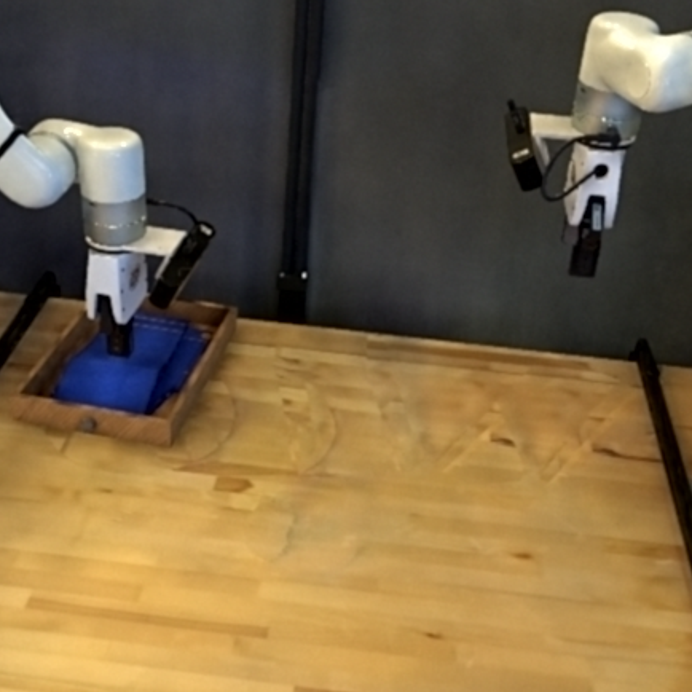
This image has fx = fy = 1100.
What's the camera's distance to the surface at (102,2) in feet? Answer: About 5.4 feet.
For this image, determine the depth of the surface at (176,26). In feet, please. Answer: About 5.5 feet.
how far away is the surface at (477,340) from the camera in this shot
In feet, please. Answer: About 6.3 feet.
